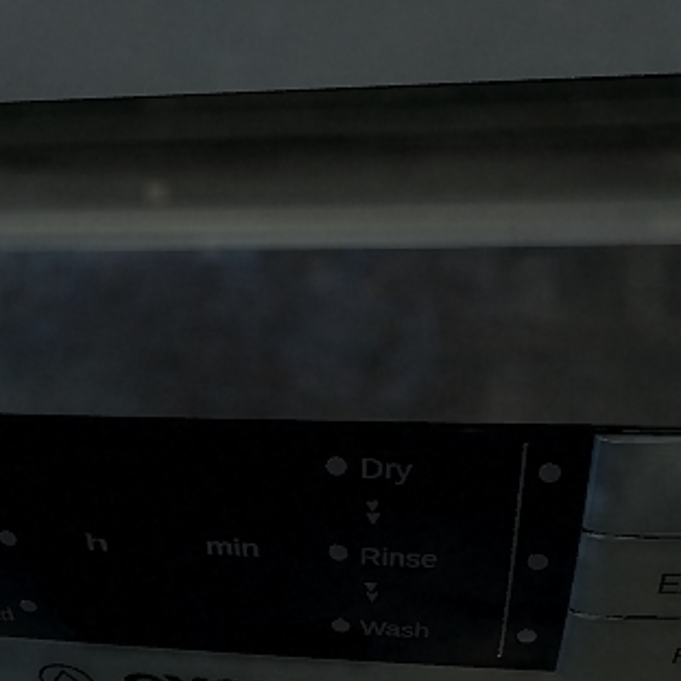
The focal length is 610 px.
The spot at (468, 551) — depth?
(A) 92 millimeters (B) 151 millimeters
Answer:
(A) 92 millimeters
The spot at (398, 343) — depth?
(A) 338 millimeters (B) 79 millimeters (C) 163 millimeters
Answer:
(B) 79 millimeters
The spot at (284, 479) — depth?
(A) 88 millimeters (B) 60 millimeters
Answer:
(A) 88 millimeters
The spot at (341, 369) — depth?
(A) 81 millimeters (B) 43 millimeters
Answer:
(A) 81 millimeters
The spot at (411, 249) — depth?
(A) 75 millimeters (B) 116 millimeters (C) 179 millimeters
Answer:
(A) 75 millimeters
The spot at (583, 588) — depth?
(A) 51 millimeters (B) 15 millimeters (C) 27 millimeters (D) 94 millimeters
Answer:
(D) 94 millimeters
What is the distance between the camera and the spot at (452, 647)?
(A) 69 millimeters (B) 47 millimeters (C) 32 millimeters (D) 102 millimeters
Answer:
(D) 102 millimeters
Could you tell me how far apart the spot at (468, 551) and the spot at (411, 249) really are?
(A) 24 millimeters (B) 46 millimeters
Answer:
(B) 46 millimeters
